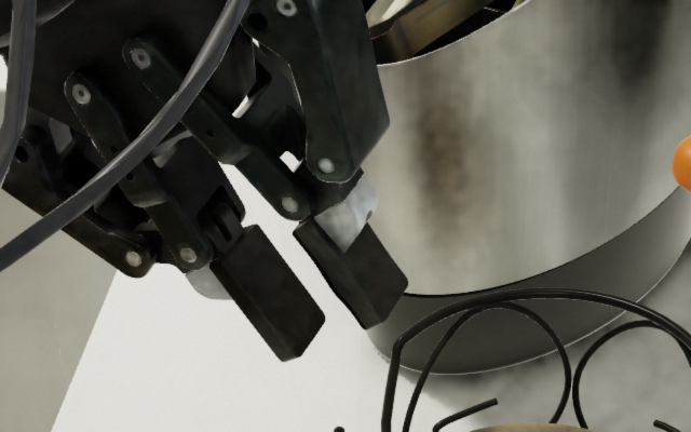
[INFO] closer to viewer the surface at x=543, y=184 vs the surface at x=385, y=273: the surface at x=385, y=273
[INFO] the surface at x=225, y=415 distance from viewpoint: 74.7 cm
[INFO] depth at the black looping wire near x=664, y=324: 63.9 cm
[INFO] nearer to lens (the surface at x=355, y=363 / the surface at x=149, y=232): the surface at x=149, y=232
